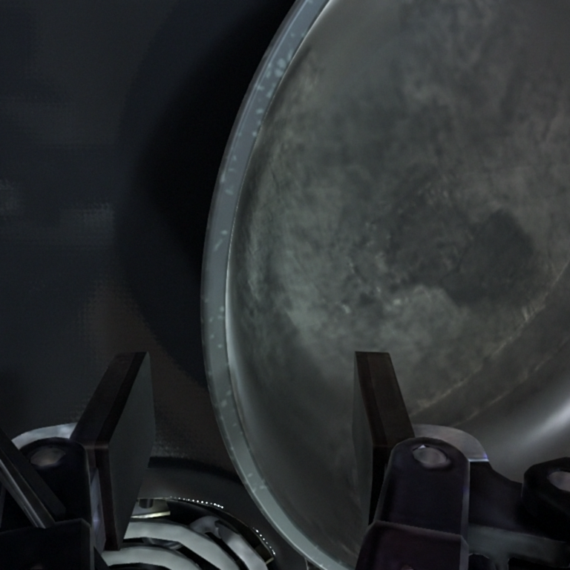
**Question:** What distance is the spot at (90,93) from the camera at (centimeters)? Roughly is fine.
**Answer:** Roughly 22 centimeters.

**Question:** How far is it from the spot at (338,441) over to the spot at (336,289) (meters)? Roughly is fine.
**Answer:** Roughly 0.06 meters.

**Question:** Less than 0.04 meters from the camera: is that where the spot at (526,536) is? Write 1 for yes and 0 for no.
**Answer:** 0

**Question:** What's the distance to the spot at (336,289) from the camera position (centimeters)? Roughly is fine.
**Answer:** Roughly 26 centimeters.

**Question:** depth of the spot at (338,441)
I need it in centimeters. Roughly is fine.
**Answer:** Roughly 27 centimeters.

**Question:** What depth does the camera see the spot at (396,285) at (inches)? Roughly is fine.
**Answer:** Roughly 11 inches.

